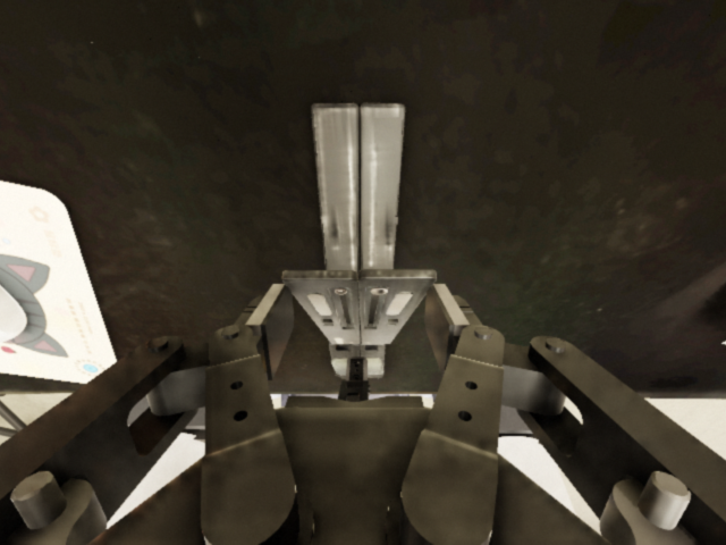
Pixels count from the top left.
[request] Can you tell if the spot at pixel <503, 426> is closer to the camera than the folded laptop stand at pixel <405, 288>?
[reply] no
[request] Which one is more distant from the lens: the spot at pixel <303, 199> or the spot at pixel <528, 292>?
[reply] the spot at pixel <528, 292>
[request] In terms of depth, which comes first from the camera: the spot at pixel <155, 57> or the spot at pixel <276, 236>?
[reply] the spot at pixel <155, 57>
[request] Are the camera and the spot at pixel <33, 55> separated by more than 100 mm?
[reply] yes
[request] Can you measure the spot at pixel <499, 239> to the folded laptop stand at pixel <405, 288>?
[reply] roughly 169 mm
[request] is the spot at pixel <499, 239> closer than 100 mm to the camera
[reply] no
